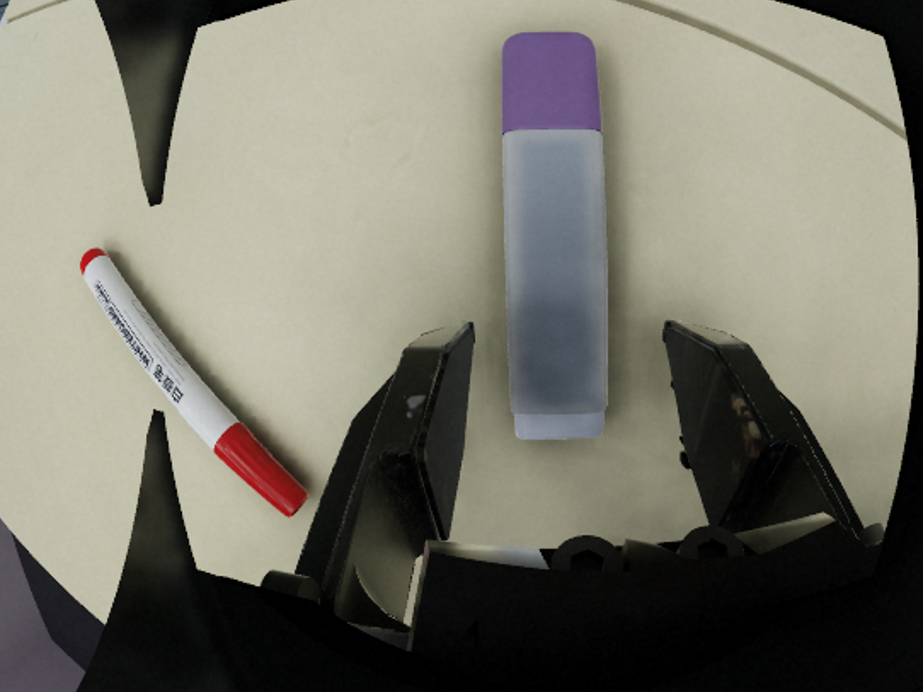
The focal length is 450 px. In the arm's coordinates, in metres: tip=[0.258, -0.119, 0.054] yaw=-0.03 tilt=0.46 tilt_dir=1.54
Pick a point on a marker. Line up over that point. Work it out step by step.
Marker: at (574, 299)
Going straight down, the gripper lands at: (569, 327)
Error right in the image ~ 0.001 m
Error up in the image ~ 0.007 m
Image right, in the arm's axes = (cos(yaw), sin(yaw)) = (cos(-0.03), sin(-0.03)) = (1.000, -0.030)
Image up, in the arm's axes = (-sin(yaw), cos(yaw)) = (0.030, 1.000)
Move = error right * image right + error up * image up = 0.001 * (1.000, -0.030) + 0.007 * (0.030, 1.000) = (0.001, 0.007) m
Target = tip + move = (0.258, -0.119) + (0.001, 0.007) = (0.259, -0.112) m
Distance to move = sqrt(0.001**2 + 0.007**2) = 0.007 m
Lined up before the move (within 0.02 m)? 0.007 < 0.02, so yes
